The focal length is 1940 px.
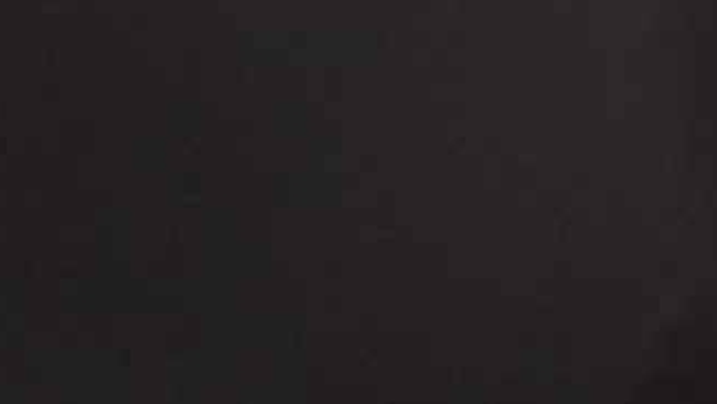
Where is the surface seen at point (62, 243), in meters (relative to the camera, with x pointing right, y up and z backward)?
(-0.014, -0.002, -0.092)

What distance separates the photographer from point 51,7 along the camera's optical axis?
0.095 metres

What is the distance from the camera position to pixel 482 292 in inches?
3.56

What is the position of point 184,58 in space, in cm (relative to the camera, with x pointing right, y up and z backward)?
(-0.8, 0.7, -9.4)

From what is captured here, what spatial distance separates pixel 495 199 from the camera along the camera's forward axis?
0.091 metres

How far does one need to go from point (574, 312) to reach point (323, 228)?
0.012 m

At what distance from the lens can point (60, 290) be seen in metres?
0.092

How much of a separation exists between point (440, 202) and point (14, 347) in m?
0.021

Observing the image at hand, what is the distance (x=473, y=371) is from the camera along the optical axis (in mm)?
90

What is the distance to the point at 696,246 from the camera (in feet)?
0.295

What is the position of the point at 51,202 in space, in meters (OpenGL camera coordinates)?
(-0.014, 0.000, -0.093)

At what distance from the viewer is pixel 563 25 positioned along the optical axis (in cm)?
9.3

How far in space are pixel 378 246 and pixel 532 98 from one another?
10mm

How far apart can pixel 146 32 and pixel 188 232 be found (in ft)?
0.033

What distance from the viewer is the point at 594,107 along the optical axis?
0.092 meters

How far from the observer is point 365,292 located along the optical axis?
0.298 ft
